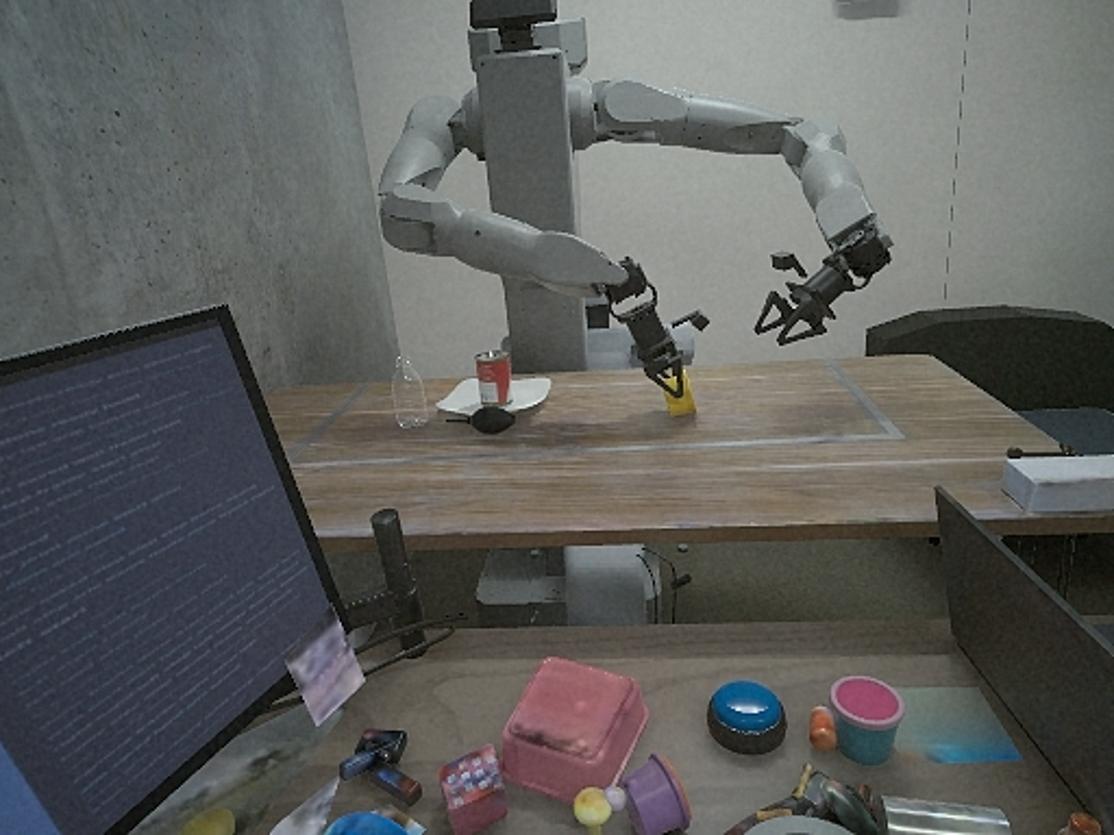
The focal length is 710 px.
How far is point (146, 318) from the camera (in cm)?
126.0
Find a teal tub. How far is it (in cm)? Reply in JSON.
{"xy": [880, 712], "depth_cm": 71.8}
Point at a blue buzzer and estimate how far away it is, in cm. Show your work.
Position in the image: (749, 720)
Opposite edges: (707, 717), (785, 717)
Span in pixels = 785 - 707 = 78 px
True span ≈ 8.2 cm
Distance = focal length · true span / span in pixels = 710 · 8.2 / 78 = 74.6 cm
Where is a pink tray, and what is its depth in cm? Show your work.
Position in the image: (558, 707)
Opposite edges: (550, 796), (597, 667)
Span in pixels = √((597 - 550)² + (796 - 667)²) = 137 px
True span ≈ 14.6 cm
Distance = focal length · true span / span in pixels = 710 · 14.6 / 137 = 75.7 cm
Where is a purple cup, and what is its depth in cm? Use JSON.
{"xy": [653, 801], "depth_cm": 64.8}
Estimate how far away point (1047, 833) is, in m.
0.647
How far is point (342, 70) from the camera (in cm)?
219.4
